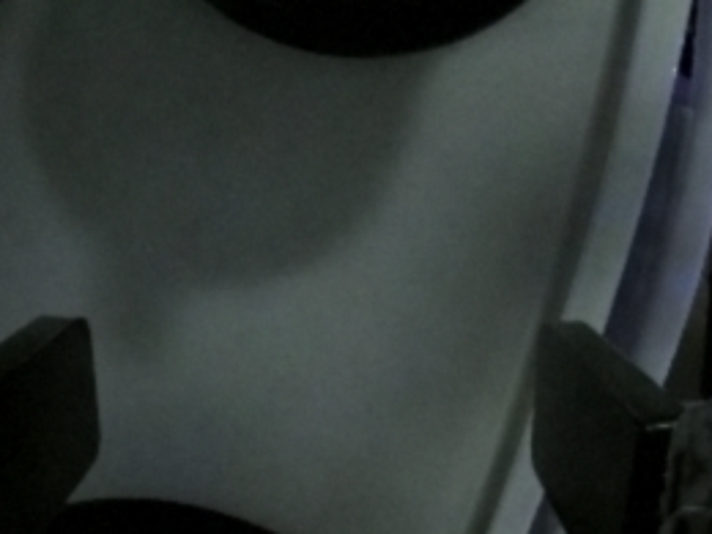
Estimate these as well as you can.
Depth-wise, how much farther is the point at x=242, y=340 than the point at x=61, y=45?
Answer:
4.5 cm.
distance from camera to the point at x=56, y=26?
Answer:
26.5 cm.
If I'm looking through this camera, how far away is the point at x=365, y=36?
Answer:
26.0 cm.
Depth reading at the point at x=384, y=187?
Answer:
28.6 cm.
What distance is the point at x=242, y=138 from the camera at?
Answer:
28.0 cm.
